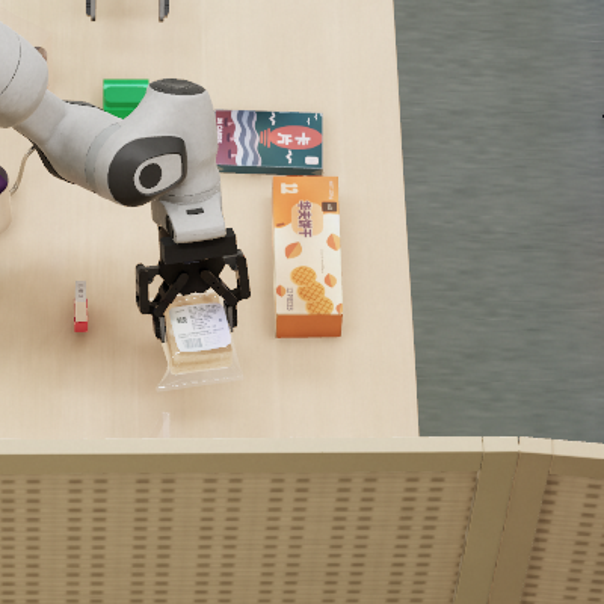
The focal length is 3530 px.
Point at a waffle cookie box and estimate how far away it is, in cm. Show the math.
Pixel: (305, 227)
Opposite edges: (273, 258), (341, 256)
Apparent size = √((341 − 273)² + (258 − 256)²) = 68 px
Actual size ≈ 8.9 cm
Distance = focal length × actual size / apparent size = 3530 × 8.9 / 68 = 462.0 cm
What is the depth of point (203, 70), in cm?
484.7
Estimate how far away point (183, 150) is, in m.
4.255
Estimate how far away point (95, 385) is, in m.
4.541
